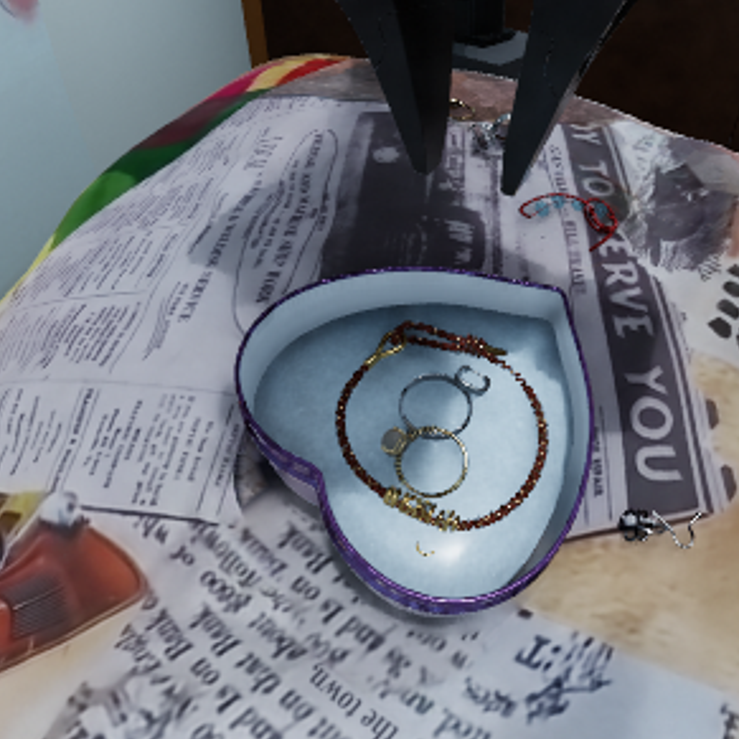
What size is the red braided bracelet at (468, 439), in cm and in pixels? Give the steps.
Actual size ≈ 6.2 cm
Endpoints: (351, 380), (540, 475)
Size in pixels = √((540 − 351)² + (475 − 380)²) = 212 px
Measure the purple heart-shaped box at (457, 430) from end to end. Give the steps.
Actual size ≈ 9.0 cm
Endpoints: (279, 475), (591, 397)
Size in pixels = √((591 − 279)² + (475 − 397)²) = 322 px
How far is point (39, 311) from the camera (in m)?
0.19
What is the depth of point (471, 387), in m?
0.14
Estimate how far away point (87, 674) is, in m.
0.10
